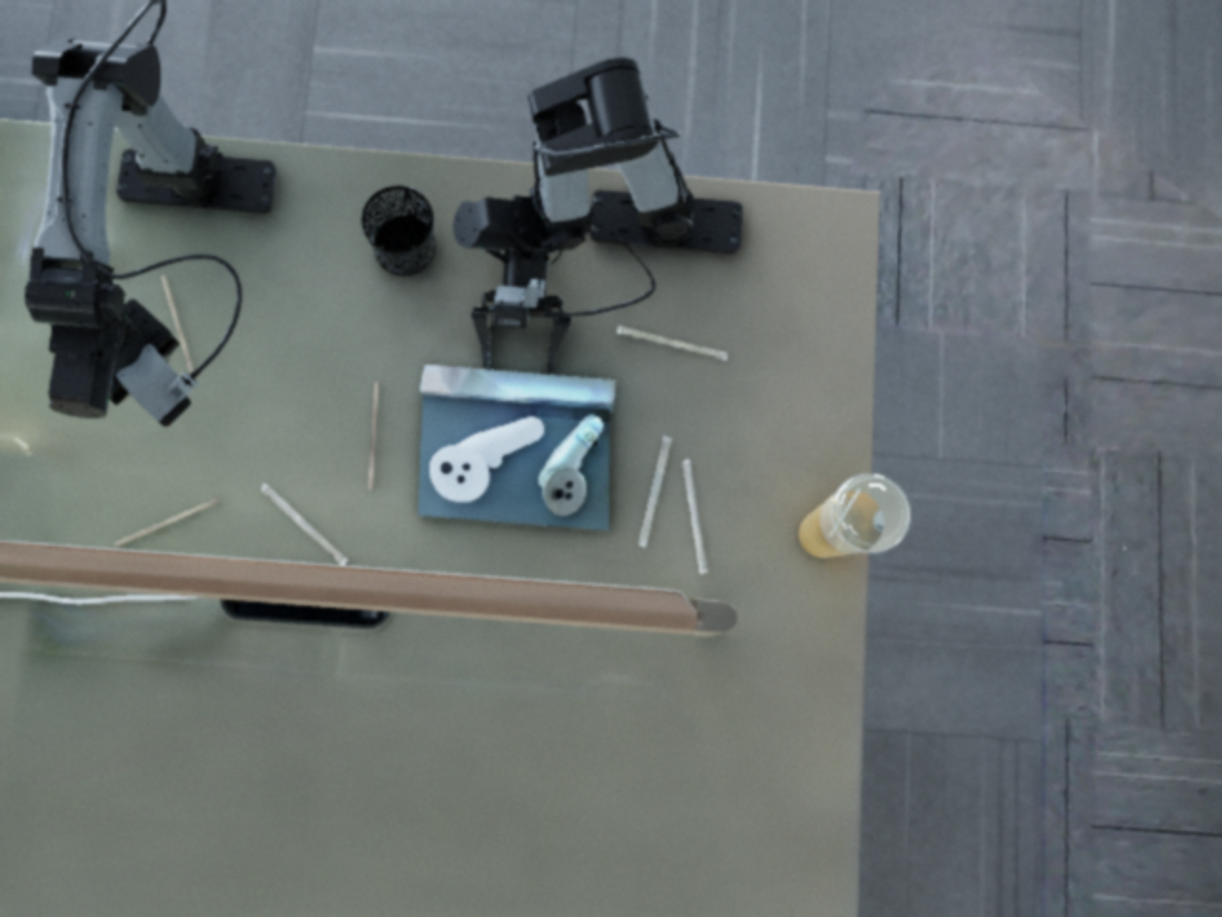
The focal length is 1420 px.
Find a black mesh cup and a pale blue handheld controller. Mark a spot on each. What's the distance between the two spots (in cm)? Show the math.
Black mesh cup: pixel (392, 237), depth ≈ 187.2 cm
Pale blue handheld controller: pixel (562, 486), depth ≈ 176.7 cm
Difference across the image ≈ 39.6 cm
Depth difference = 187.2 - 176.7 = 10.5 cm
Total distance = sqrt(difference across the image^2 + depth difference^2) = sqrt(39.6^2 + 10.5^2) = 41.0 cm
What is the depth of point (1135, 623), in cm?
258.4
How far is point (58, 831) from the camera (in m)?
1.701
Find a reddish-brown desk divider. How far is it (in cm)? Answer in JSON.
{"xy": [600, 604], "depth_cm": 161.9}
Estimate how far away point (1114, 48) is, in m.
2.821
